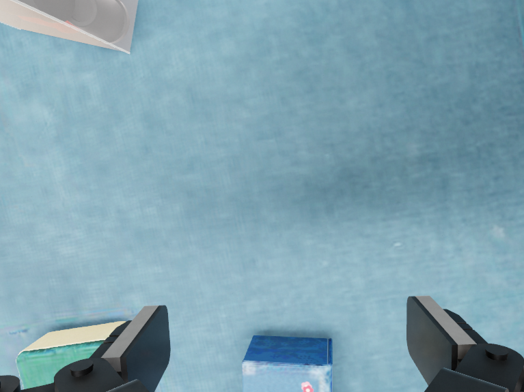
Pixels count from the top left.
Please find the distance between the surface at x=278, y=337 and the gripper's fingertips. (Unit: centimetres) Around 12.9 cm, I'd say.
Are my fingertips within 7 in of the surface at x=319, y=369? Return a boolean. true
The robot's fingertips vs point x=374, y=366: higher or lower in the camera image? The robot's fingertips are higher in the camera image.
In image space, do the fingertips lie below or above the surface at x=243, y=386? The fingertips appear above the surface at x=243, y=386 in the frame.
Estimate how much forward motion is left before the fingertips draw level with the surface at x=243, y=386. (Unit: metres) About 0.080 m.
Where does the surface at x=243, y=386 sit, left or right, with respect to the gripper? I'm going with left.
